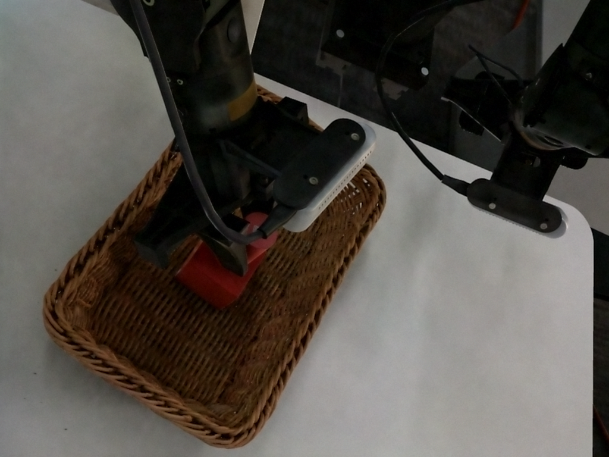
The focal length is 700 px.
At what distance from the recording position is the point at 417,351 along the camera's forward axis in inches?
27.61

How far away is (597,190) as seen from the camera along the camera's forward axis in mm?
1306

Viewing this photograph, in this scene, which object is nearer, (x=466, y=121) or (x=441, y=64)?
(x=466, y=121)

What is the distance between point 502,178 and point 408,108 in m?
1.258

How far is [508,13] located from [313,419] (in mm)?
1764

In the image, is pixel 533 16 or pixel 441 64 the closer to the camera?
pixel 533 16

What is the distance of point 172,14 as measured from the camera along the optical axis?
358mm

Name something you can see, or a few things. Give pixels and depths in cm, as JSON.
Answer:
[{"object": "brown wicker basket", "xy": [328, 263], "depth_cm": 63.2}]

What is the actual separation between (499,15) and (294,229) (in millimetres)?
1848

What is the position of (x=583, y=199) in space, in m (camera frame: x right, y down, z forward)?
(0.511, -0.054, 1.284)

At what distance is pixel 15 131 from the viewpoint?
0.599 m

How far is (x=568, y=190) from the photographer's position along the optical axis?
4.177 ft

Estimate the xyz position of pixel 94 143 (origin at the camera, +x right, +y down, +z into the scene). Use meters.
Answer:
(-0.187, -0.075, 0.625)

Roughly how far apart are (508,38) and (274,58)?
53.7 centimetres

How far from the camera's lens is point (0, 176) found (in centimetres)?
58.2

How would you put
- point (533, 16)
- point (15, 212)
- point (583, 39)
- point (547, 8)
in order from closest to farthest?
point (583, 39)
point (15, 212)
point (547, 8)
point (533, 16)

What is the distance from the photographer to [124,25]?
0.674 metres

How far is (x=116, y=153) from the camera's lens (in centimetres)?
63.1
